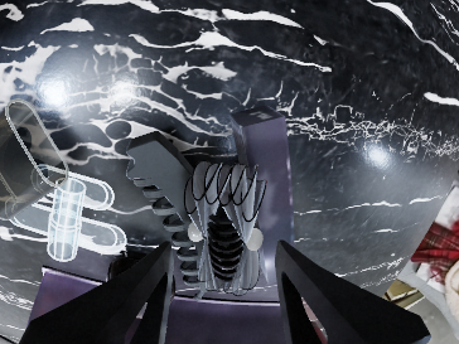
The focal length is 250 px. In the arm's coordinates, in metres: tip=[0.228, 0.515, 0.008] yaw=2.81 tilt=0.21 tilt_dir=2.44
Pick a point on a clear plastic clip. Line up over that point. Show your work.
Clear plastic clip: at (102, 237)
Going straight down, the gripper lands at: (222, 246)
Offset right in the image: about -0.067 m
Offset up in the image: about -0.011 m (measured in the arm's xy plane; from this camera angle, the point appears above the landing spot)
Image right, in the arm's axes = (cos(yaw), sin(yaw)) = (cos(2.81), sin(2.81)) = (-0.946, 0.326)
Image up, in the arm's axes = (-sin(yaw), cos(yaw)) = (-0.326, -0.946)
Move = offset right * image right + offset up * image up = -0.067 * (-0.946, 0.326) + (-0.011) * (-0.326, -0.946) = (0.067, -0.011) m
New position = tip + move = (0.228, 0.515) + (0.067, -0.011) = (0.295, 0.504) m
Distance to move = sqrt(0.067^2 + (-0.011)^2) = 0.068 m
Lined up already (within 0.02 m)? 0.068 >= 0.02, so no
